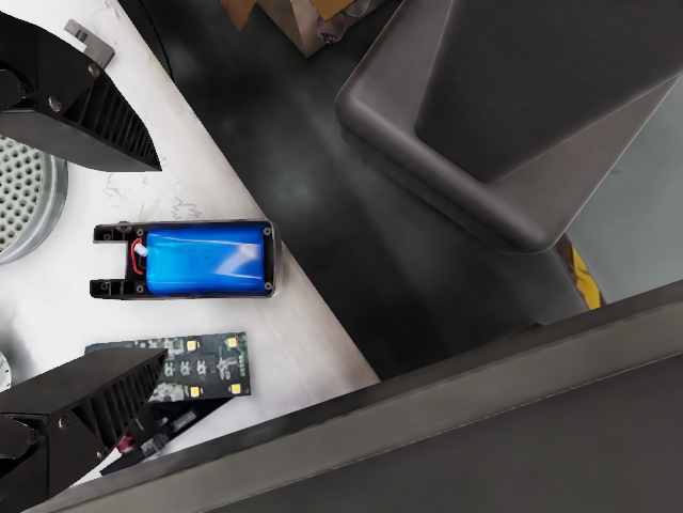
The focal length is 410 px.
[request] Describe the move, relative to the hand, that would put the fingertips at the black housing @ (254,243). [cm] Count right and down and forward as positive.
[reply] (2.9, -0.8, 5.8)
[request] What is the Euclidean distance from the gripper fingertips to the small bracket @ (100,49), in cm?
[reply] 16.5
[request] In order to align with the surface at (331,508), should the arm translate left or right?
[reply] right
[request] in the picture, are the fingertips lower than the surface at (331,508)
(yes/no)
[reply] no
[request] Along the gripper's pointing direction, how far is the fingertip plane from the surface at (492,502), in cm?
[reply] 0.7
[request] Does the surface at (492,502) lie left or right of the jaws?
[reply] right
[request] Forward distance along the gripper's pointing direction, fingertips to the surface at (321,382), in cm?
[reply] 8.2
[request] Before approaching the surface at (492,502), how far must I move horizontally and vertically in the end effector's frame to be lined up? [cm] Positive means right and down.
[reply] (14.6, 10.1)
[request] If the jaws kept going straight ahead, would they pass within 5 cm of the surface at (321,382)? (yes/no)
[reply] no
